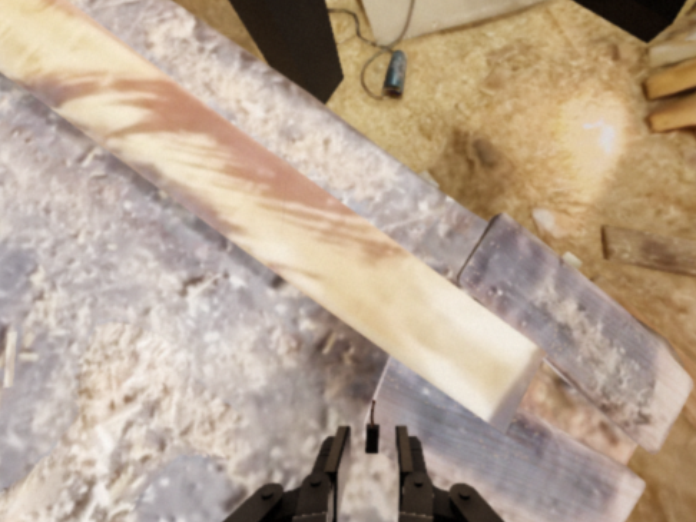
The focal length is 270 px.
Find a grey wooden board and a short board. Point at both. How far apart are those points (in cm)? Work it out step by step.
Grey wooden board: pixel (544, 306), depth ≈ 18.5 cm
Short board: pixel (633, 253), depth ≈ 61.1 cm
Gap across the image ≈ 44.8 cm
Depth gap = 61.1 − 18.5 = 42.6 cm
Total distance = √(gap across the image² + depth gap²) = √(44.8² + 42.6²) = 61.8 cm
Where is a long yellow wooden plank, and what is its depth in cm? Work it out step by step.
Pixel: (307, 238)
Edge pixels: (189, 210), (245, 133)
Apparent size = √((245 − 189)² + (210 − 133)²) = 95 px
Physical size ≈ 4.5 cm
Depth = focal length × physical size / apparent size = 270 × 4.5 / 95 = 12.8 cm
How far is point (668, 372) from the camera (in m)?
0.180
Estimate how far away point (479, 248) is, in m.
0.190
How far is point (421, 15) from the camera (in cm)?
85.6
